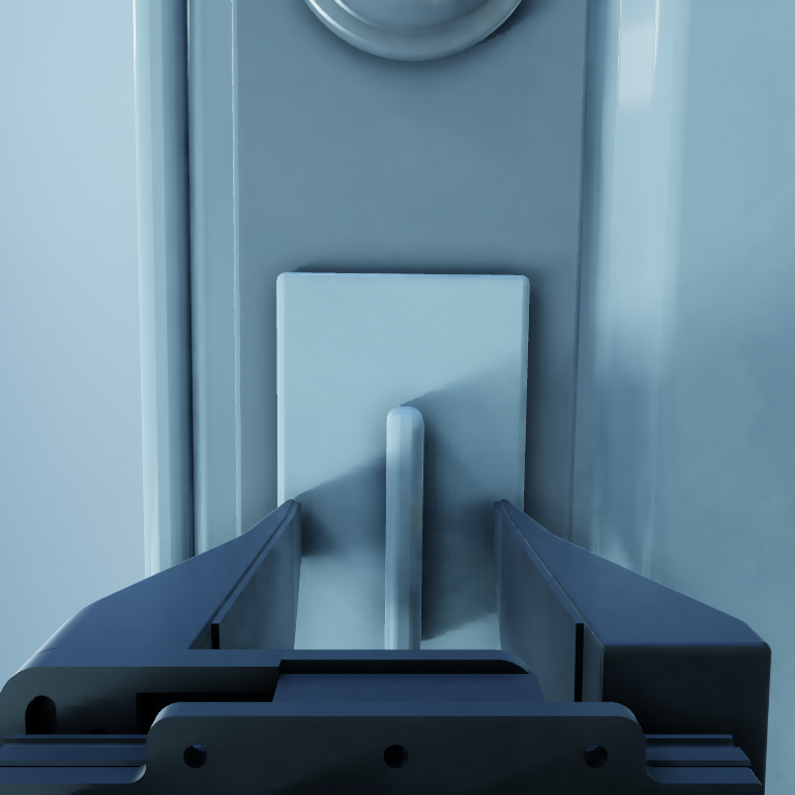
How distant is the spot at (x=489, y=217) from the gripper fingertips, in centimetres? 6.5
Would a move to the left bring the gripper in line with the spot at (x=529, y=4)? nope
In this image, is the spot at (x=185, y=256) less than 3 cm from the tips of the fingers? nope
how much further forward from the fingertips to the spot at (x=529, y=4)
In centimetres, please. 0.5
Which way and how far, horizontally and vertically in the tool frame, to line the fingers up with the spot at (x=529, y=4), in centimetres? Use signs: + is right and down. (2.6, -10.3)
